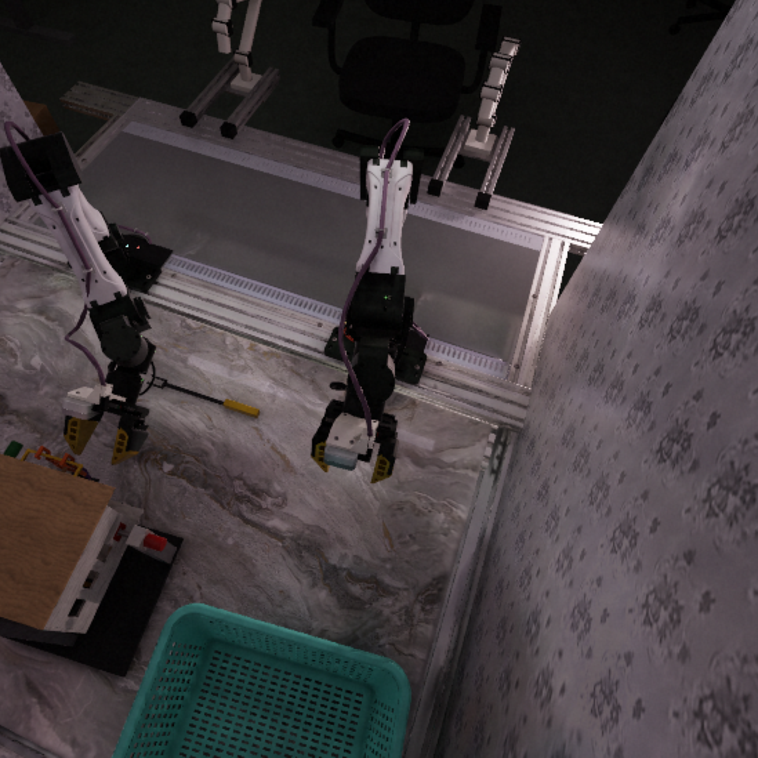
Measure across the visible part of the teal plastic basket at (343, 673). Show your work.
Actual size ≈ 34.7 cm
Edges: (142, 680), (408, 680)
Size in the image = 408 - 142 = 266 px
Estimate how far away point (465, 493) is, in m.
0.92
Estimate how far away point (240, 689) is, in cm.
76.1
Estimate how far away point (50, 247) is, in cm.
118.7
